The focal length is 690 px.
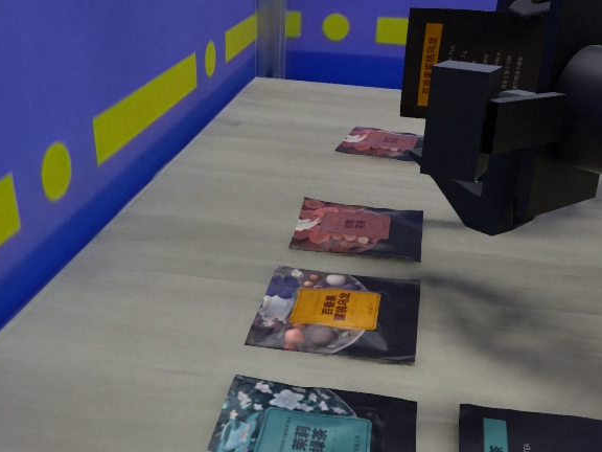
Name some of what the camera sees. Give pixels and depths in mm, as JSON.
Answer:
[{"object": "packet", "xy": [332, 321], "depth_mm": 386}]

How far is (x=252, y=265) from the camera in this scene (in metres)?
0.450

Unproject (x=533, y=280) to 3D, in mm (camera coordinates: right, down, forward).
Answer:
(152, 36, 442)

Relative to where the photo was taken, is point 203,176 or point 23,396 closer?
point 23,396

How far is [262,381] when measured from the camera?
0.342 meters

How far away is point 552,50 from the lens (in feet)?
0.960

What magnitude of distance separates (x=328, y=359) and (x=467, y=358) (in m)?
0.075

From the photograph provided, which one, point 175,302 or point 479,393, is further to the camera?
point 175,302

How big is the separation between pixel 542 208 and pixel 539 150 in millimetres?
33

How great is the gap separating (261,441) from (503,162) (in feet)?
0.561

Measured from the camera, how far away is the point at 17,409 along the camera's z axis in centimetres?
32.4

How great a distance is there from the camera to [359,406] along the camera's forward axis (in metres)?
0.326

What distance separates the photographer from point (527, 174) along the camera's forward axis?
0.314 metres

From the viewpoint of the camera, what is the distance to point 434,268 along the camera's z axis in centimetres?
45.3

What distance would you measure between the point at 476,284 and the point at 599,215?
16.9 cm

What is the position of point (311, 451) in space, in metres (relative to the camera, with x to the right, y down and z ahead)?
(0.005, 0.097, 0.297)

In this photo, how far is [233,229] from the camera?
495 millimetres

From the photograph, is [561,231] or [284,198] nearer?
[561,231]
